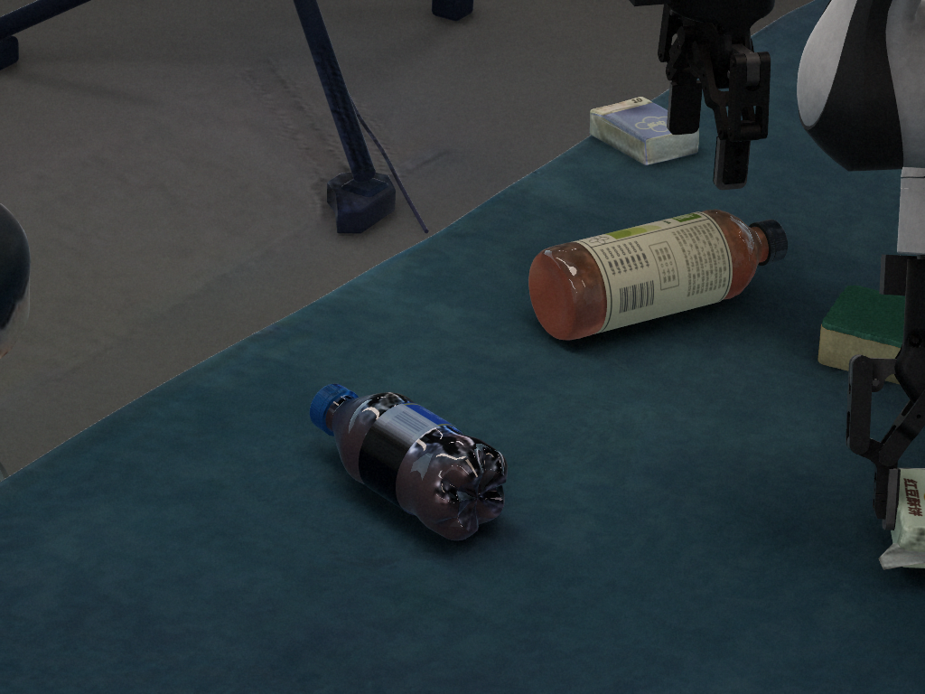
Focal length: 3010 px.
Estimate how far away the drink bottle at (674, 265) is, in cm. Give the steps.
Actual size ≈ 17.8 cm
Edge pixels: (531, 300), (767, 244)
Size in the image = √((767 − 531)² + (300 − 244)²) = 243 px
Distance from the camera = focal length × actual size / size in the image = 3010 × 17.8 / 243 = 220.5 cm
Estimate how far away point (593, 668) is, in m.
1.717
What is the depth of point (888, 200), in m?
2.280
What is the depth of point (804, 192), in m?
2.287
